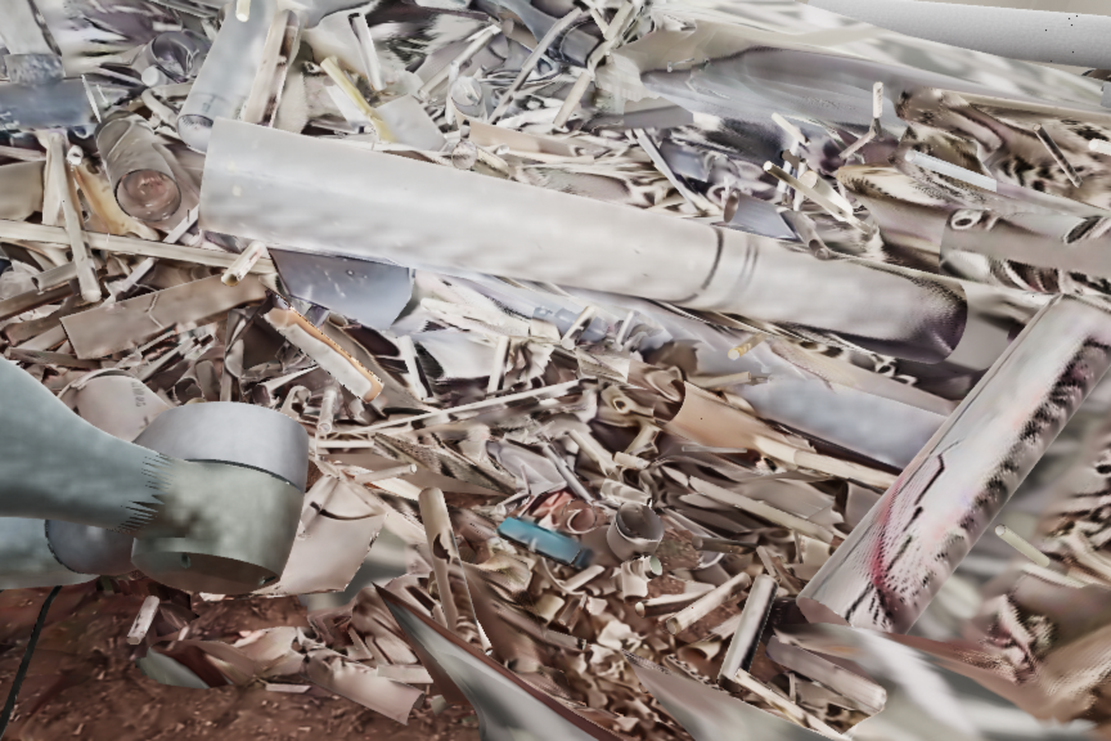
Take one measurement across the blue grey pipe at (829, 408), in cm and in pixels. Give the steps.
Real size ≈ 12.0 cm
Edges: (819, 442), (837, 383)
Size in pixels = √((837 - 819)² + (442 - 383)²) = 62 px
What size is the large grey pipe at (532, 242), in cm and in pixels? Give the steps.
Real size ≈ 133.3 cm
Edges: (203, 171), (961, 336)
Size in pixels = √((961 - 203)² + (336 - 171)²) = 776 px
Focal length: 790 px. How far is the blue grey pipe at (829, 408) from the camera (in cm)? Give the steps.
Distance from the camera = focal length · real size / size in pixels = 790 · 12.0 / 62 = 152.9 cm
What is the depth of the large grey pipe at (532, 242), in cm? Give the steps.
Distance from the camera = focal length · real size / size in pixels = 790 · 133.3 / 776 = 135.7 cm
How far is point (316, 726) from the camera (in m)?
0.982
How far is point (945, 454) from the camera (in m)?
1.231
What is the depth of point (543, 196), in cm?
133.3
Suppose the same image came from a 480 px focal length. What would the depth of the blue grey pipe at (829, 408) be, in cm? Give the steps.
Distance from the camera = focal length · real size / size in pixels = 480 · 12.0 / 62 = 92.9 cm
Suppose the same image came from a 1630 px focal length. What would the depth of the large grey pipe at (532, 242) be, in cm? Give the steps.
Distance from the camera = focal length · real size / size in pixels = 1630 · 133.3 / 776 = 280.0 cm
